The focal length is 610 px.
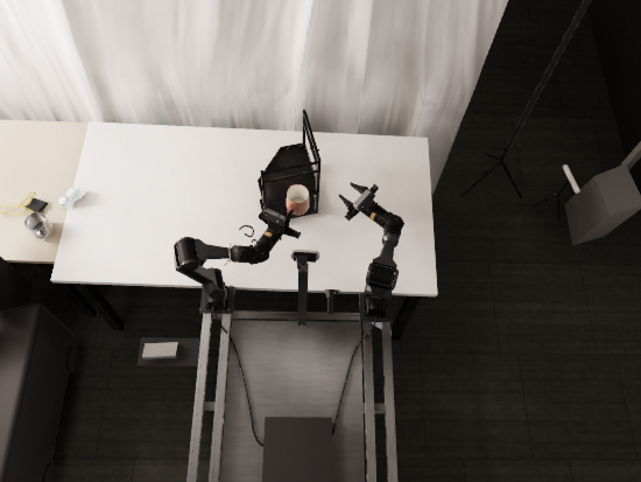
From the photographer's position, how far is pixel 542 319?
313.3 cm

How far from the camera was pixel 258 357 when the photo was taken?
225.5cm

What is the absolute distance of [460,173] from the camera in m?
3.506

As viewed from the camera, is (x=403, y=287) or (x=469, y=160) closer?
(x=403, y=287)

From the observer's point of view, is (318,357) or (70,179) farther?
(70,179)

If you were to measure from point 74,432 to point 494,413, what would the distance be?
1963 mm

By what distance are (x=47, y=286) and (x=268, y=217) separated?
1613mm

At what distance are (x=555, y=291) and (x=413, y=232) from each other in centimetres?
116.7

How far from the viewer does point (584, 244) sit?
3332 millimetres

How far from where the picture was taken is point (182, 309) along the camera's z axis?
308.9cm

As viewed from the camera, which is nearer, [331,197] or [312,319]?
[312,319]

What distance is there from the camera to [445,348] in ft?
10.000

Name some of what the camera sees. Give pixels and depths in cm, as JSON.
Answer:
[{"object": "pink mug", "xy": [298, 204], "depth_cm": 219.1}, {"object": "steel cup", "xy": [36, 219], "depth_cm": 241.9}]

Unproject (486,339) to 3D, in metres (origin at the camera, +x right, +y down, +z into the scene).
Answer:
(0.842, 0.496, 3.076)

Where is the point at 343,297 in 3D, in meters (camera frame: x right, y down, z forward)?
(0.118, 0.289, 3.149)

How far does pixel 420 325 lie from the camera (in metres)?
3.097

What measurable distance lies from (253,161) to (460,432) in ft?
5.200

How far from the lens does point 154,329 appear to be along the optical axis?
9.973ft
